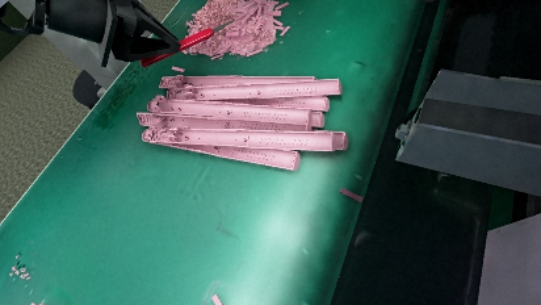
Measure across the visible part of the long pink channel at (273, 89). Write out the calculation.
Physical size: about 29.4 cm
Opposite edges: (166, 95), (341, 86)
Size in the image = sqrt((341 - 166)^2 + (95 - 86)^2) = 175 px
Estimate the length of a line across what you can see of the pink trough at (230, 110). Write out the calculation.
Physical size: about 27.6 cm
Opposite edges: (148, 103), (312, 117)
Size in the image = sqrt((312 - 148)^2 + (117 - 103)^2) = 165 px
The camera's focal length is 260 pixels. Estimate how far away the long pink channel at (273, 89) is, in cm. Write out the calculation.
Distance = focal length * physical size / size in the image = 260 * 29.4 / 175 = 43.7 cm
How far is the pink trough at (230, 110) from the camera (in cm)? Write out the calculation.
Distance = focal length * physical size / size in the image = 260 * 27.6 / 165 = 43.5 cm
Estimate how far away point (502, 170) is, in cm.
25.4
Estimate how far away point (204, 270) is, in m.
0.342
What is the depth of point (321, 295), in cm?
30.2
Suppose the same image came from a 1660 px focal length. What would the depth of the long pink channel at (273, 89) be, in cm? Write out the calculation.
Distance = focal length * physical size / size in the image = 1660 * 29.4 / 175 = 278.9 cm
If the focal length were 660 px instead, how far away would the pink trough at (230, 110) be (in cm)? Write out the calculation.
Distance = focal length * physical size / size in the image = 660 * 27.6 / 165 = 110.4 cm
